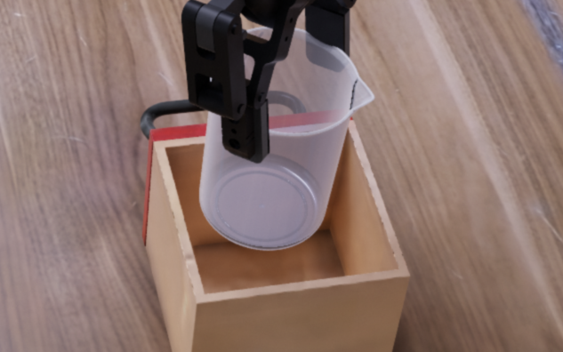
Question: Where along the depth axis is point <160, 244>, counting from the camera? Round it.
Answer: 104 centimeters.

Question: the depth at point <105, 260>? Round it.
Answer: 108 centimeters.

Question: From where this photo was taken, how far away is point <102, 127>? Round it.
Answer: 115 centimeters.

